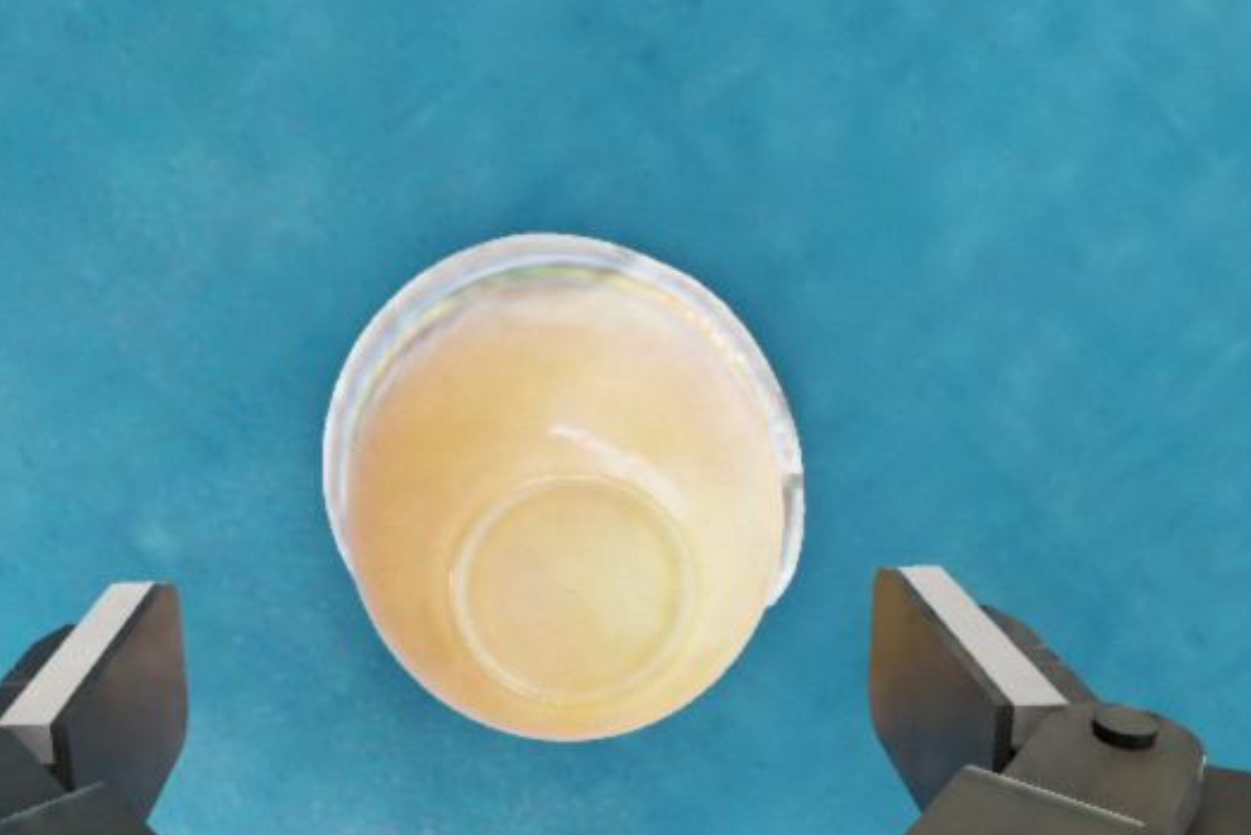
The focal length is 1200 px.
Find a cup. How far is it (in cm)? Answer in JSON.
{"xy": [560, 446], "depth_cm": 17.0}
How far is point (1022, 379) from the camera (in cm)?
22.5
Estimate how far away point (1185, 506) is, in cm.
23.0
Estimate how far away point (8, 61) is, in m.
0.214
